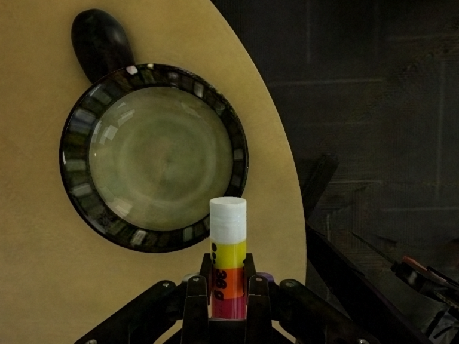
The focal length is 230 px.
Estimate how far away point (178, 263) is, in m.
0.31
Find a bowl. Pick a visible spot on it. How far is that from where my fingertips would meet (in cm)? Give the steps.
Where the fingertips would meet: at (228, 264), depth ≈ 19.1 cm
Bowl: at (156, 160), depth ≈ 29.0 cm
Forward = object depth - fingertip depth = 29.0 - 19.1 = 9.9 cm
Right of the fingertips ≈ -9.3 cm
Down from the fingertips ≈ -9.4 cm
Total distance = √(forward² + right² + down²) = √(9.9² + (-9.3)² + (-9.4)²) = 16.5 cm
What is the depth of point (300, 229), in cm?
29.9
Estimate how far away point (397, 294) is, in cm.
105.3
